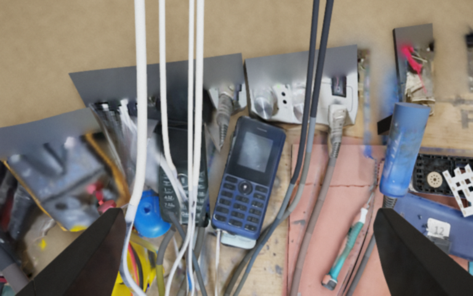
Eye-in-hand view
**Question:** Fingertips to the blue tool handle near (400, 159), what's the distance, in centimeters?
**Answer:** 26.1

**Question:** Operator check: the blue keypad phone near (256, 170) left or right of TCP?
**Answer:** right

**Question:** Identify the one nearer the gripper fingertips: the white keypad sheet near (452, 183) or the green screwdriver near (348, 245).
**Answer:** green screwdriver

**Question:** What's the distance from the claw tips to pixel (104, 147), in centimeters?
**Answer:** 25.4

